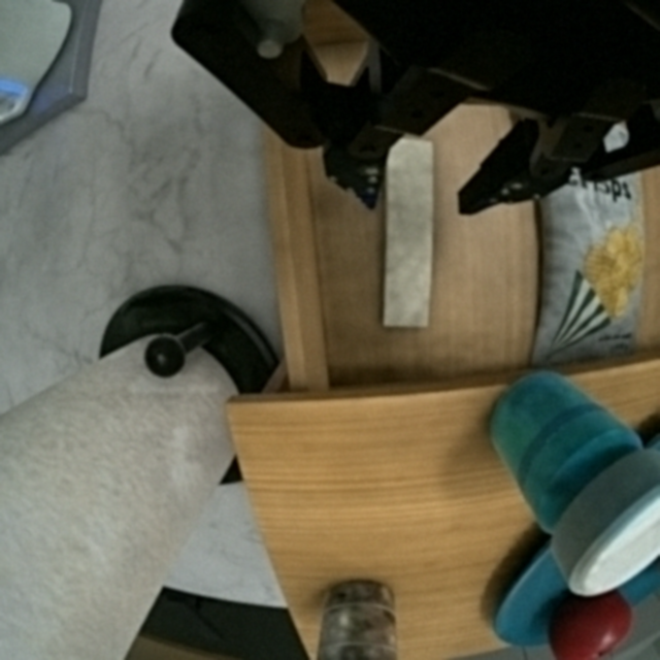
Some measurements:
the black roll holder at pixel column 218, row 334 camera range (metres) = 0.27
true distance the white bar at pixel column 416, row 169 to the black roll holder at pixel column 218, row 334 (metres) = 0.20
the surface at column 573, row 617 distance from lens (metres) = 0.13
sensor-to-white bar at pixel column 416, row 169 distance (metres) = 0.19
